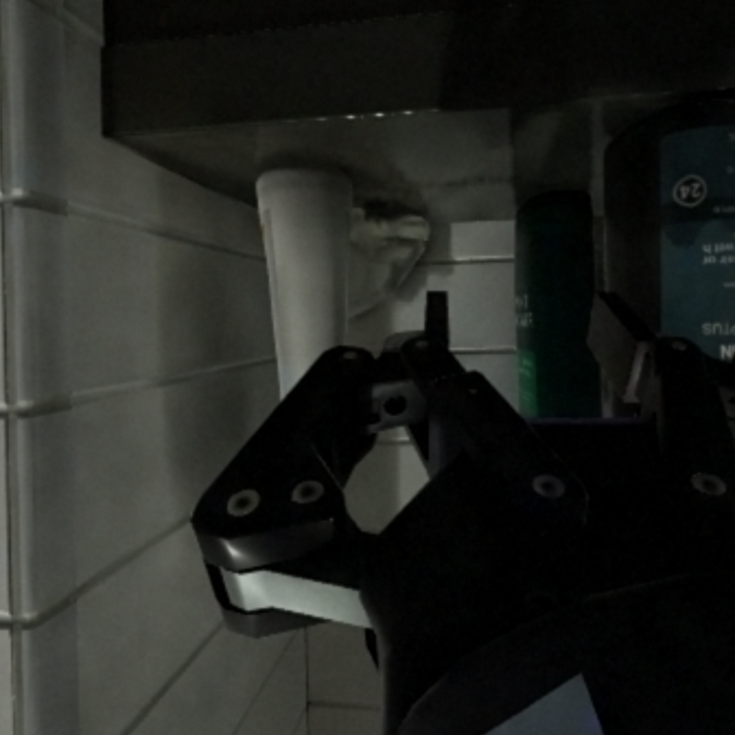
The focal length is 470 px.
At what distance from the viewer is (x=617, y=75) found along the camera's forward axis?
5.74 inches

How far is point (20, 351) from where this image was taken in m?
0.19

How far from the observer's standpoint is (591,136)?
18.2 cm

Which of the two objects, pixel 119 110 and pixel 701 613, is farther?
pixel 119 110

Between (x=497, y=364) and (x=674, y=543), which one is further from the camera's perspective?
(x=497, y=364)

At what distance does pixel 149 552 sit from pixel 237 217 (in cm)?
19.5

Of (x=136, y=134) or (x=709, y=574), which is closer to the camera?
(x=709, y=574)

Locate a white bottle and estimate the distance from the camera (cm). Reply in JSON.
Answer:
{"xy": [305, 285], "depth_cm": 22.1}

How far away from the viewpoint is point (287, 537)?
0.08 metres

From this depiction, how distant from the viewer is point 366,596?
72 millimetres

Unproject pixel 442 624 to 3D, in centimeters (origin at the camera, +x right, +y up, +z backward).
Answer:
(1.1, -3.2, -6.4)

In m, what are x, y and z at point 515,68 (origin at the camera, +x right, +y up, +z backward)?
(0.057, 0.113, -0.156)

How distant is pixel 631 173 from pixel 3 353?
24.1 centimetres

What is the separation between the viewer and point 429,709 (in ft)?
0.16

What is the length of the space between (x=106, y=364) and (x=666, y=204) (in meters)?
0.23

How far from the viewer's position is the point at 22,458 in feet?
0.63

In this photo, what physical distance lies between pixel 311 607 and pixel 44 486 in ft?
0.51

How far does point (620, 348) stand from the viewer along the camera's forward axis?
0.13 metres
